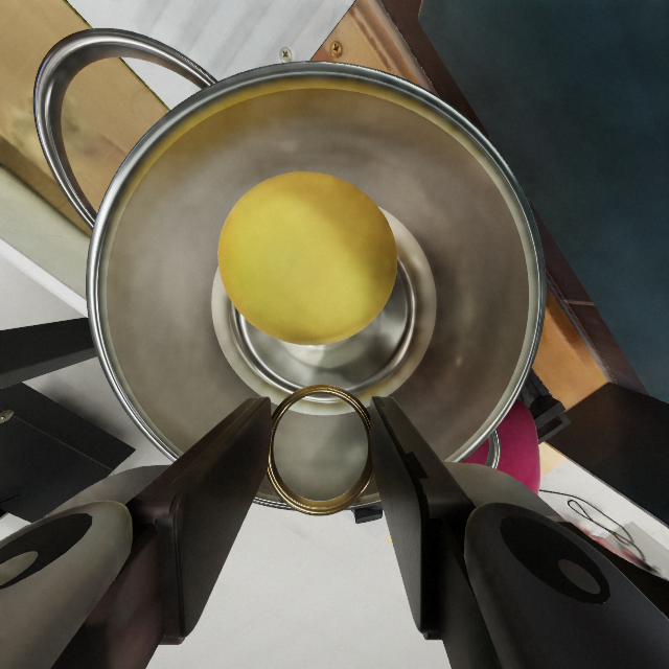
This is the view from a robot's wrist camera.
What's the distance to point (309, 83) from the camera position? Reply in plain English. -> Approximately 4.2 centimetres.
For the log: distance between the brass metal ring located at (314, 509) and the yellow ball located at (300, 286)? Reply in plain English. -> roughly 6.2 centimetres
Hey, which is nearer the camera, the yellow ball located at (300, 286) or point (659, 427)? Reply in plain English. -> I'd say the yellow ball located at (300, 286).
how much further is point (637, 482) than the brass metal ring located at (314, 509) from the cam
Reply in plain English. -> Point (637, 482) is 8.0 centimetres farther back.
